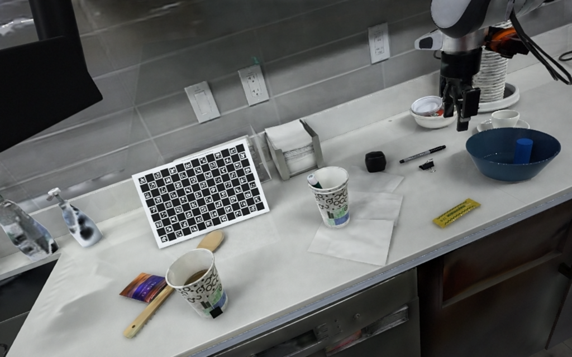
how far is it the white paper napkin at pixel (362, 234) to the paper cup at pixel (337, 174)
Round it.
0.14 m.
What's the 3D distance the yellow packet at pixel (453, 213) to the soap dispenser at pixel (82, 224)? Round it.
0.96 m.
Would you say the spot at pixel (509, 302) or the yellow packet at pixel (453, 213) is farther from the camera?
The spot at pixel (509, 302).
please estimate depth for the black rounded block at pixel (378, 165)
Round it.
0.83 m.
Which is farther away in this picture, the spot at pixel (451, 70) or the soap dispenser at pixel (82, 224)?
The soap dispenser at pixel (82, 224).
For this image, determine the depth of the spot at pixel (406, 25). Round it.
1.01 m.
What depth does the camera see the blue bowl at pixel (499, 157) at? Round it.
0.76 m.
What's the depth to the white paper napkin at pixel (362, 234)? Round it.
0.66 m.
